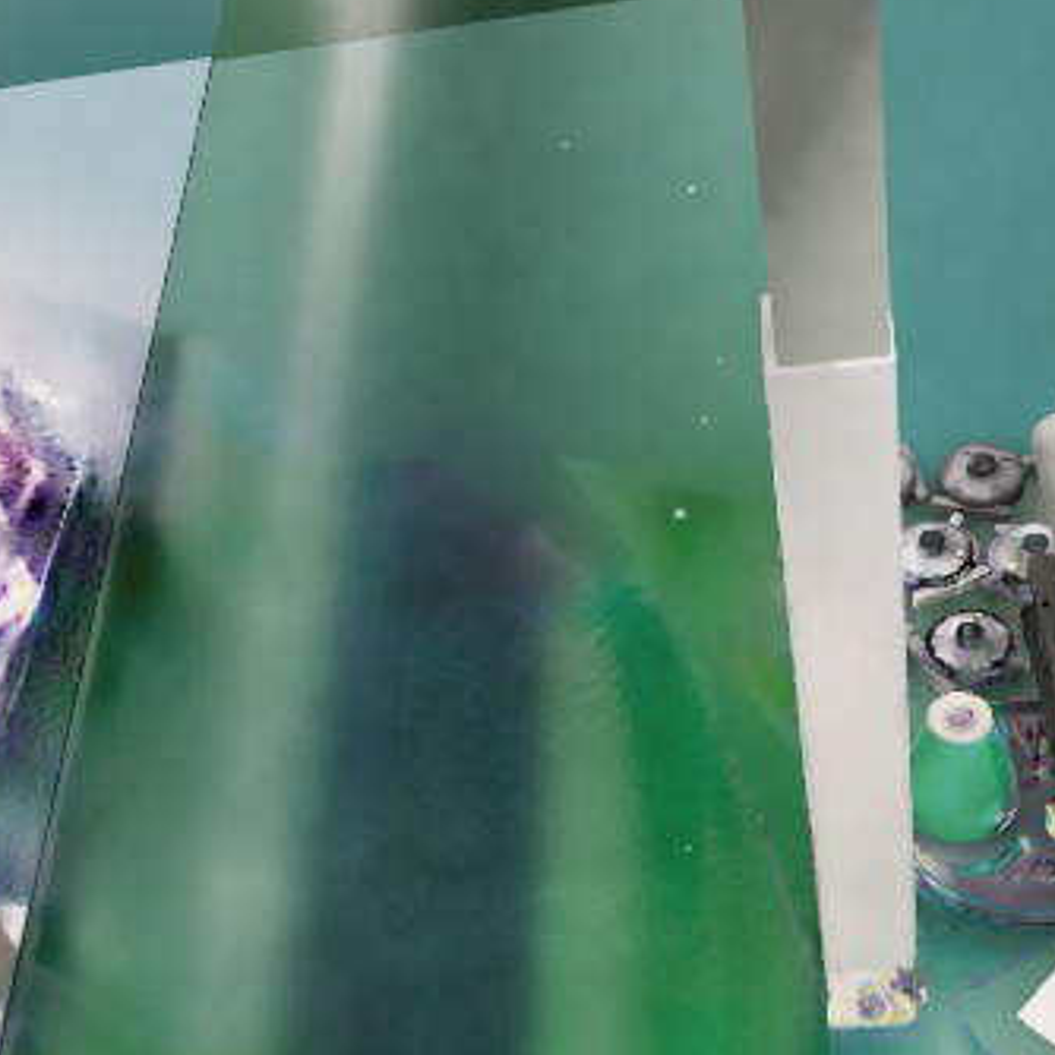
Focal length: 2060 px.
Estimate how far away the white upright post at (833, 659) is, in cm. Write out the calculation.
Real size: about 4.6 cm
Endpoints: (792, 662), (906, 656)
Size in pixels = sqrt((906 - 792)^2 + (662 - 656)^2) = 114 px
Distance = focal length * real size / size in pixels = 2060 * 4.6 / 114 = 83.1 cm
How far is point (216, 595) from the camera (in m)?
1.32
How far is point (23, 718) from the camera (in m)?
1.29
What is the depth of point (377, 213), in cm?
152.3
